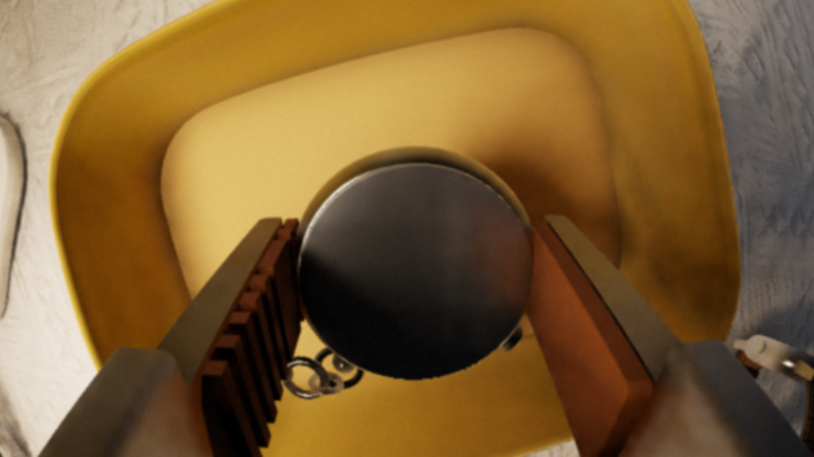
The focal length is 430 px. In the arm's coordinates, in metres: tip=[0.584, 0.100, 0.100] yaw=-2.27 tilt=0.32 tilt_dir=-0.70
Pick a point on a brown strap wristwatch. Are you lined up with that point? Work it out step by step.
Brown strap wristwatch: pixel (759, 356)
Going straight down, the gripper lands at: (408, 225)
Error right in the image ≈ 0.131 m
Error up in the image ≈ -0.042 m
Image right, in the arm's axes = (cos(yaw), sin(yaw)) = (cos(-2.27), sin(-2.27)) = (-0.644, -0.765)
Image up, in the arm's axes = (-sin(yaw), cos(yaw)) = (0.765, -0.644)
Move = error right · image right + error up · image up = 0.131 · (-0.644, -0.765) + (-0.042) · (0.765, -0.644) = (-0.116, -0.073) m
New position = tip + move = (0.584, 0.100) + (-0.116, -0.073) = (0.468, 0.027) m
Length of the move = √((-0.116)² + (-0.073)²) = 0.137 m
Lined up (within 0.02 m)? 0.137 ≥ 0.02, so no
